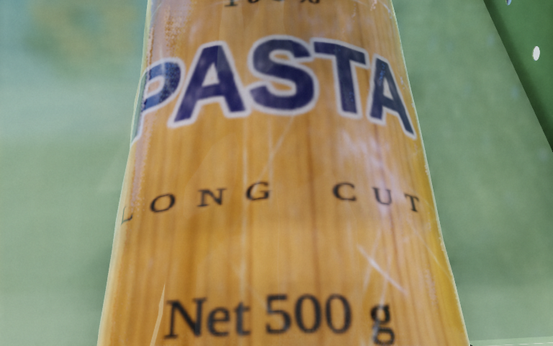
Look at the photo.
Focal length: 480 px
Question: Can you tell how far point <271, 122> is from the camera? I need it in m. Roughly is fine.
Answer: Estimated at 0.09 meters.

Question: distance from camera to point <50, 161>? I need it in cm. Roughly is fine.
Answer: Point <50, 161> sits about 16 centimeters away.

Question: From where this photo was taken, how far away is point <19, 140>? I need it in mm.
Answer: Approximately 164 millimeters.

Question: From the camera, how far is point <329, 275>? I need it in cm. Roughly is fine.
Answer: 7 centimeters or so.

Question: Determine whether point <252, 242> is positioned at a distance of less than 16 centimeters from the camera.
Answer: yes

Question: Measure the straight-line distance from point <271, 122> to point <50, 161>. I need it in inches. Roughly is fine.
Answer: roughly 4 inches

